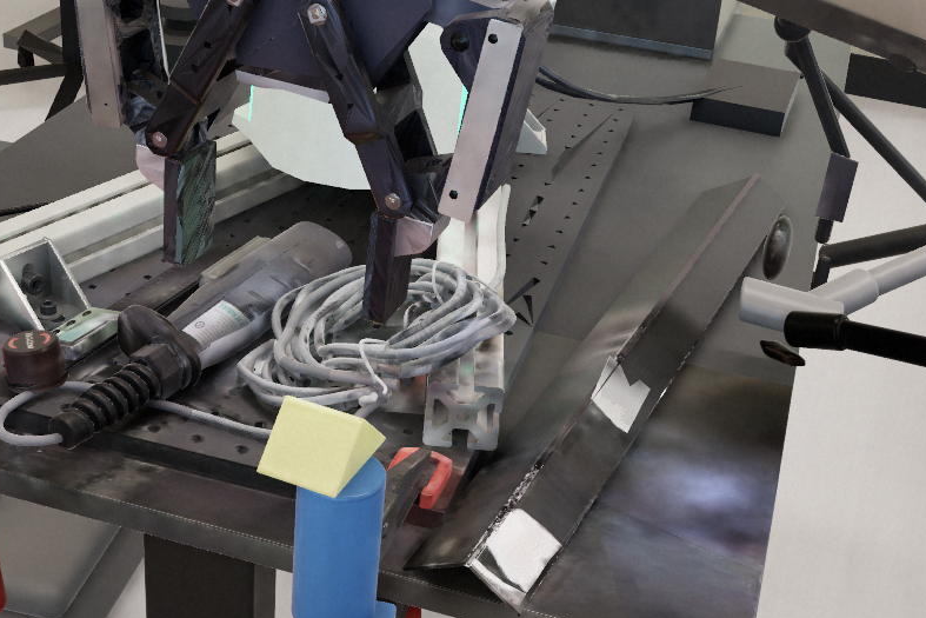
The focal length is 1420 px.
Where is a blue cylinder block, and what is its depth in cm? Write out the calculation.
Pixel: (342, 535)
Opposite edges: (294, 543), (379, 549)
Size in the image = √((379 - 294)² + (549 - 543)²) = 85 px
True size ≈ 2.9 cm
Depth = focal length × true size / size in the image = 1420 × 2.9 / 85 = 48.4 cm
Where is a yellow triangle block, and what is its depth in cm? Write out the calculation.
Pixel: (330, 444)
Opposite edges: (270, 432), (364, 463)
Size in the image = √((364 - 270)² + (463 - 432)²) = 99 px
True size ≈ 3.3 cm
Depth = focal length × true size / size in the image = 1420 × 3.3 / 99 = 47.3 cm
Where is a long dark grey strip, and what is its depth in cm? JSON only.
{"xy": [614, 397], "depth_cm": 80.2}
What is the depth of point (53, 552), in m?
1.635
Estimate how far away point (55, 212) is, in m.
0.880
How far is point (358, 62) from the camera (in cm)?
39.1
